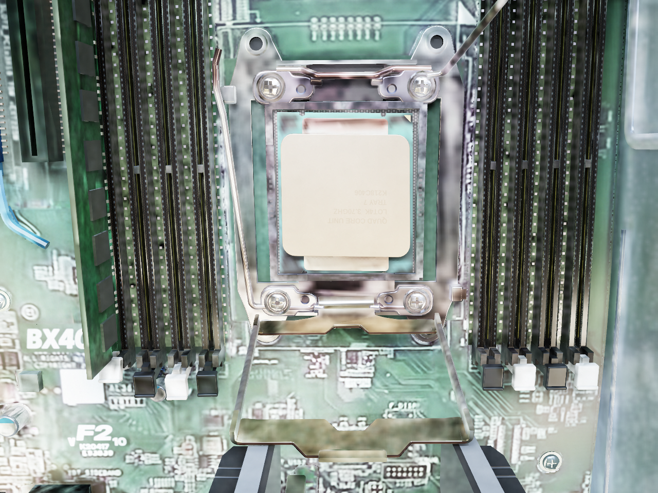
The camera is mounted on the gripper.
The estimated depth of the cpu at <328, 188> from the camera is 19.9 cm.
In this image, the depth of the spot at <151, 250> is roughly 20.4 cm.
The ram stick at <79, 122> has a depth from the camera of 17.9 cm.
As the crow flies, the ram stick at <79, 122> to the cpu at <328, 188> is 7.8 cm.
